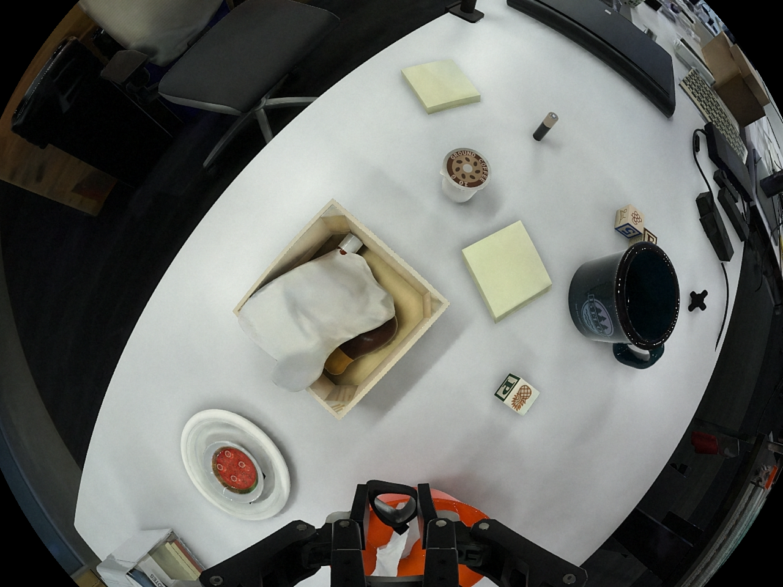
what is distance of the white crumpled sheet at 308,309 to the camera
25 centimetres
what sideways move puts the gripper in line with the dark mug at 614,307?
20 centimetres right
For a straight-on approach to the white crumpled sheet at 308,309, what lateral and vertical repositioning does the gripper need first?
7 centimetres left and 12 centimetres up
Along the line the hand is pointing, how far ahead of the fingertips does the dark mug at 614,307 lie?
5 centimetres
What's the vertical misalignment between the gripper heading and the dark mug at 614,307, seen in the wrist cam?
11 centimetres up
